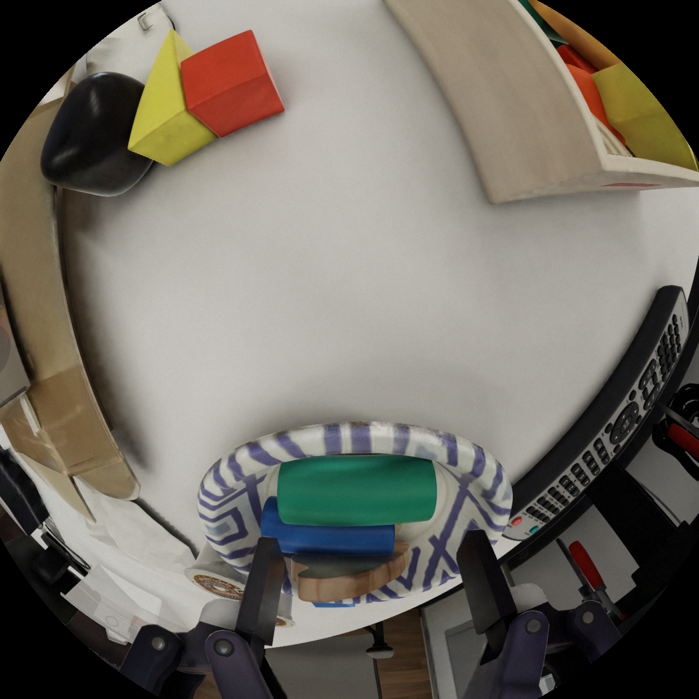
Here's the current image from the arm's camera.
The distance from the camera to the point at (563, 424) exceeds that to the small wooden box at (526, 155) by 3 inches.
From where the picture was taken, the remote control at (554, 481) is about 4 inches away.
From the lens, the green block at (301, 495) is about 3 inches away.
Relative to the camera, the red block at (240, 71) sits at a depth of 2 inches.
Looking through the camera, the point at (608, 296) is about 4 inches away.
The image puts the point at (439, 331) at a depth of 4 inches.
The actual distance between the point at (276, 259) and the red block at (240, 71) is close to 3 inches.
